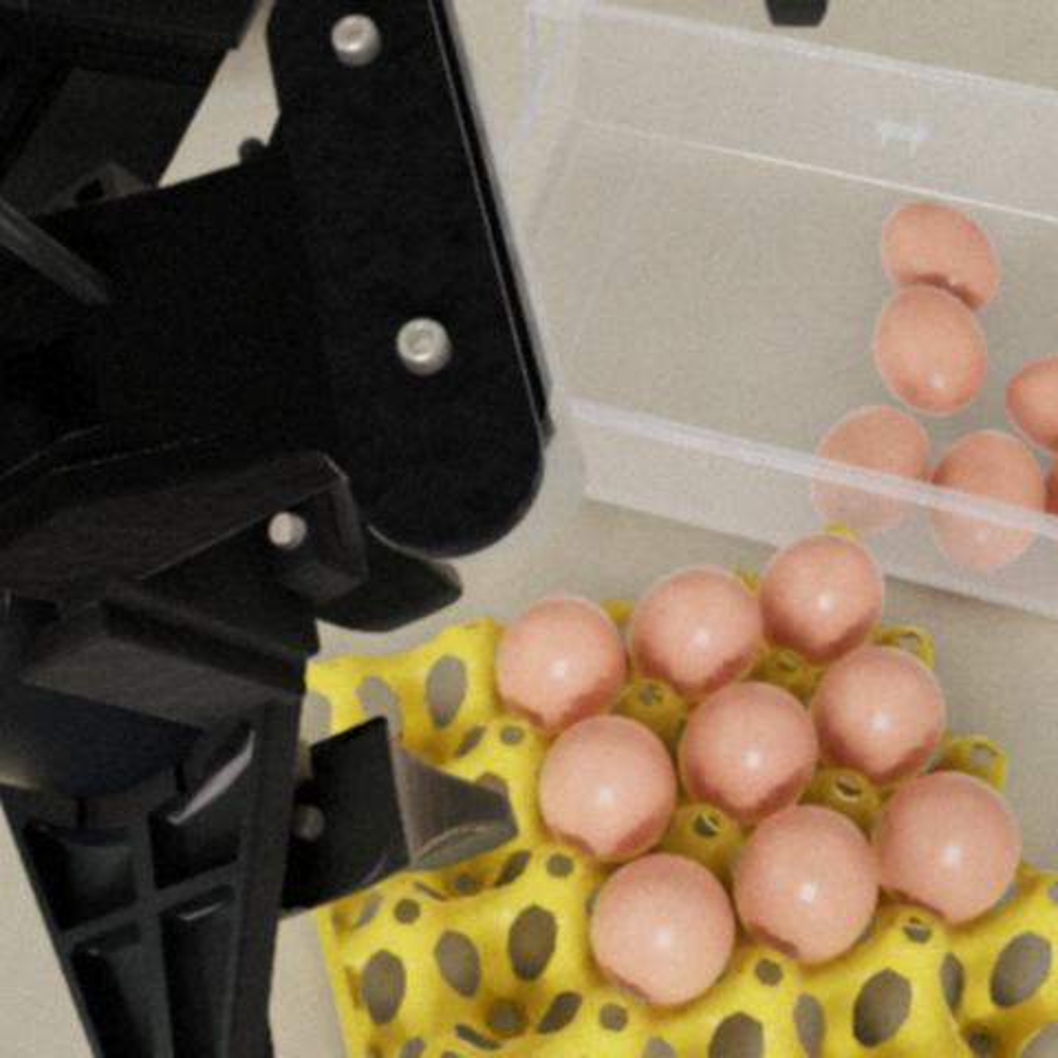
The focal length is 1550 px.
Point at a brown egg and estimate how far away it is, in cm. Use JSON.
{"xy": [702, 638], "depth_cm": 50.0}
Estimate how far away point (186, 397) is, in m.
0.174
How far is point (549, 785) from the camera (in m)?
0.478
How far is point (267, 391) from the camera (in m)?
0.171
